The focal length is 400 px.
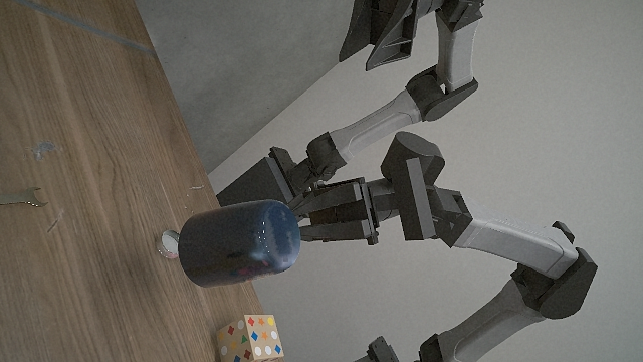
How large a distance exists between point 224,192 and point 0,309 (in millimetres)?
634

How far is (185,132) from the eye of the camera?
731mm

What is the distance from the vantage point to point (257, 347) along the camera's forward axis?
49.5cm

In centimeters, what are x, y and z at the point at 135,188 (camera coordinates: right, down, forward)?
(-26.4, 1.1, 56.0)

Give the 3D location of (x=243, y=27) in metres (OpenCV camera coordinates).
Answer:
(-0.226, -0.444, 1.146)

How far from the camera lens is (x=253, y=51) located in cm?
125.2

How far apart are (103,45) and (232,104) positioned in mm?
754

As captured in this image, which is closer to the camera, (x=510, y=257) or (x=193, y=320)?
(x=193, y=320)

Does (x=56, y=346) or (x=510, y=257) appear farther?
(x=510, y=257)

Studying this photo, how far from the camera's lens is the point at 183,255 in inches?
15.81

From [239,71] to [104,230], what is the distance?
3.017 feet

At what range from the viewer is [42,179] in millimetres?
458

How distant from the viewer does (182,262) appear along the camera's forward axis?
403 millimetres

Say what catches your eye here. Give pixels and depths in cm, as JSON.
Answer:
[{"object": "dark blue cup", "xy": [225, 231], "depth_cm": 37.9}, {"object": "spanner", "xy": [24, 195], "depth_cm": 42.8}]

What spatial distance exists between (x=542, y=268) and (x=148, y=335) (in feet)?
1.79

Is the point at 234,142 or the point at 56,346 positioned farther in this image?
the point at 234,142

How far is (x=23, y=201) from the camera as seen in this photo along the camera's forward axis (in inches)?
16.67

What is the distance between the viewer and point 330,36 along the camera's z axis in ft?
4.47
